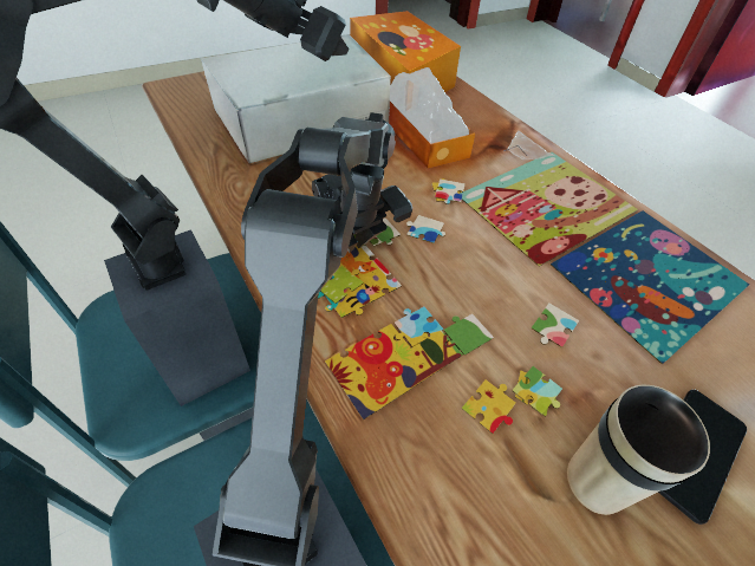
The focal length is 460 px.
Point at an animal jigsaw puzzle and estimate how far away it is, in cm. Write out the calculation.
Position in the image: (381, 383)
Endpoints: (380, 337), (413, 387)
Apparent size = √((413 - 380)² + (387 - 337)²) = 60 px
Physical size ≈ 9.0 cm
Distance from the camera = focal length · physical size / apparent size = 460 · 9.0 / 60 = 69.0 cm
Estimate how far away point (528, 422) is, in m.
0.617
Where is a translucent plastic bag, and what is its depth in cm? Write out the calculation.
Position in the image: (416, 103)
Endpoints: (408, 120), (446, 95)
Apparent size = √((446 - 408)² + (120 - 95)²) = 45 px
Physical size ≈ 10.1 cm
Distance from the camera = focal length · physical size / apparent size = 460 · 10.1 / 45 = 103.2 cm
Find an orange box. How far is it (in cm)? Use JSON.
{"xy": [421, 149], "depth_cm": 98.7}
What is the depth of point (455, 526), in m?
0.525
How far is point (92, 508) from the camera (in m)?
0.701
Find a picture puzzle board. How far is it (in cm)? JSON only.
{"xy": [651, 253], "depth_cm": 85.6}
